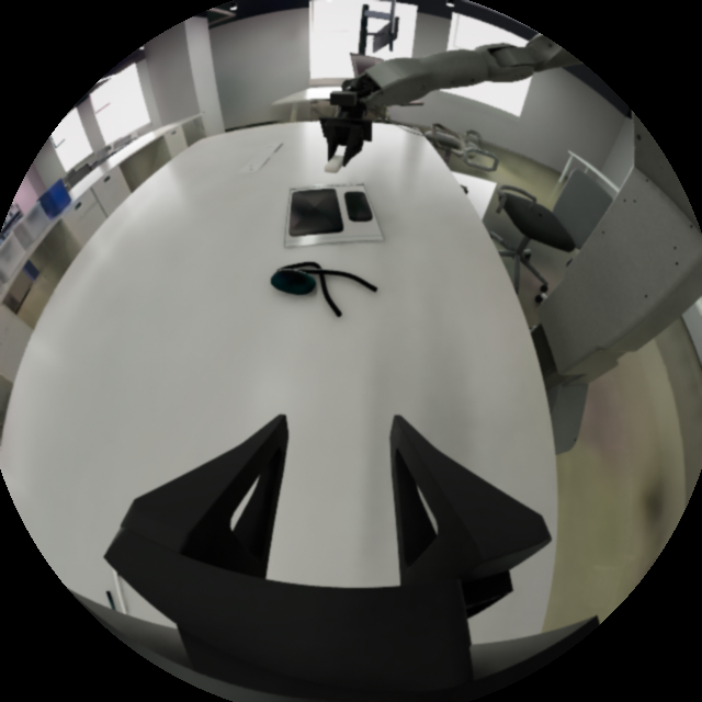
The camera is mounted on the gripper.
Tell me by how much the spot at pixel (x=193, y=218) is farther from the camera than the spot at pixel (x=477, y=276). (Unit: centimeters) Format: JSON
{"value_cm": 7.6}
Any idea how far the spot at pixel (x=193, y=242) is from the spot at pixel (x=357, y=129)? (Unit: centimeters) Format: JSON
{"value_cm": 38.1}
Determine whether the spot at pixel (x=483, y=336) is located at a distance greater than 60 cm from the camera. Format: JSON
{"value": false}
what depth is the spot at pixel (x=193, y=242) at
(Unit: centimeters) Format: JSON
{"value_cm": 41.0}
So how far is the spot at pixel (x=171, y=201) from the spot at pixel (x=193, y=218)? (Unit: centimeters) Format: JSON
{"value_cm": 20.8}
